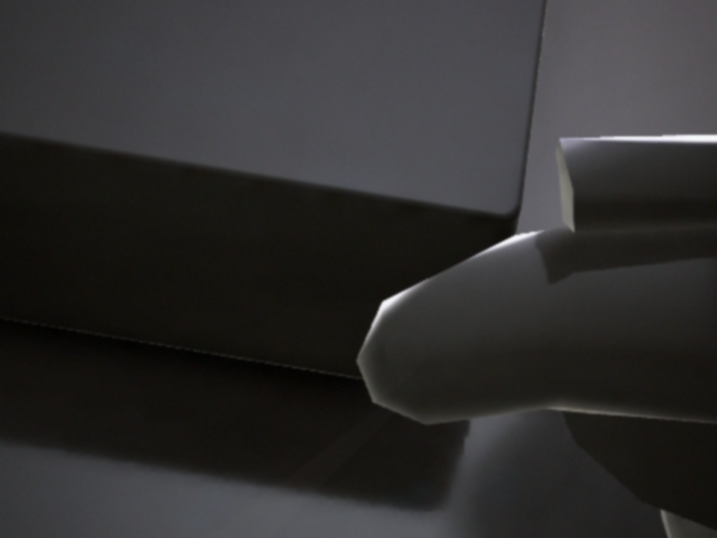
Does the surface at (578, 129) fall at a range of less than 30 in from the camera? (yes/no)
yes
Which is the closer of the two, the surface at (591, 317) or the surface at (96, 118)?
the surface at (591, 317)
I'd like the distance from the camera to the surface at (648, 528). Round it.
roughly 20 in
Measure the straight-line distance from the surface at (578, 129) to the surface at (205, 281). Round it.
roughly 5 in
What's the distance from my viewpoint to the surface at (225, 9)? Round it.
roughly 20 in
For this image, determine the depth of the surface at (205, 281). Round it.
roughly 20 in
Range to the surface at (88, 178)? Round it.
roughly 19 in
